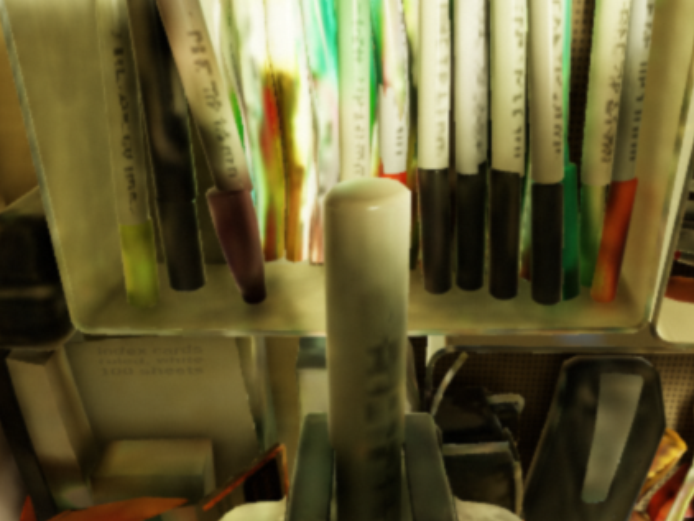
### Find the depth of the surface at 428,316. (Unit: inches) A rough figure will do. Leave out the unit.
11

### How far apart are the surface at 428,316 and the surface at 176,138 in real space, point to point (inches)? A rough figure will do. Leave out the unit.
5

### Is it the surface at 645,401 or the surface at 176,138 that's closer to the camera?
surface at 176,138

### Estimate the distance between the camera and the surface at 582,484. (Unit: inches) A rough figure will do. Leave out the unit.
12

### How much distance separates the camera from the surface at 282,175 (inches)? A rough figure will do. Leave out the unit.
11

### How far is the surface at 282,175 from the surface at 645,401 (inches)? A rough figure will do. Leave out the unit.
7

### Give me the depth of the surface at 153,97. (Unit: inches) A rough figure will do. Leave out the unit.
9

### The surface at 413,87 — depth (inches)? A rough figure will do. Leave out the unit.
10

